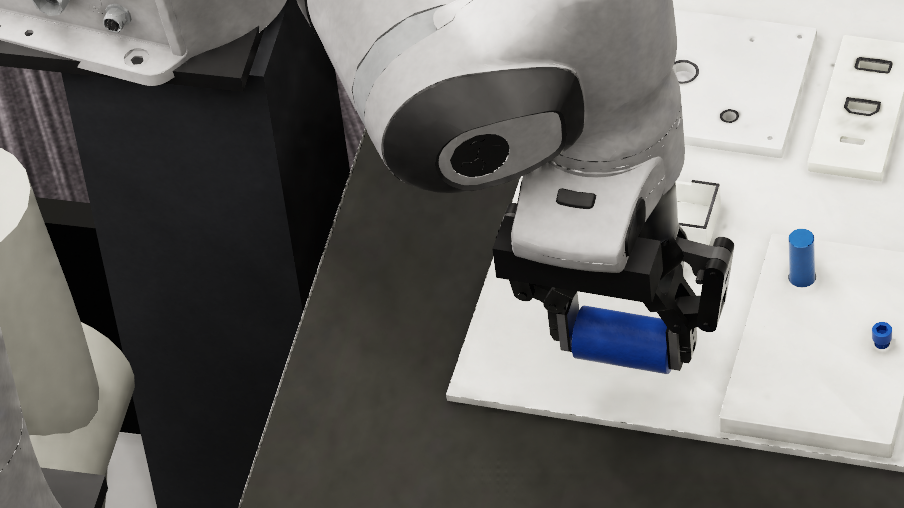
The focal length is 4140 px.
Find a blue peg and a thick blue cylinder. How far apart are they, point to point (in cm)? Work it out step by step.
Blue peg: at (799, 267), depth ≈ 249.6 cm
Thick blue cylinder: at (608, 327), depth ≈ 243.9 cm
Gap in the image plane ≈ 12.2 cm
Depth gap = 249.6 - 243.9 = 5.7 cm
Straight-line distance = sqrt(gap in the image plane^2 + depth gap^2) = sqrt(12.2^2 + 5.7^2) = 13.5 cm
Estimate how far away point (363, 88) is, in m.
2.216
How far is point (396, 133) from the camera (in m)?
2.195
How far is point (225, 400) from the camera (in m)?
2.962
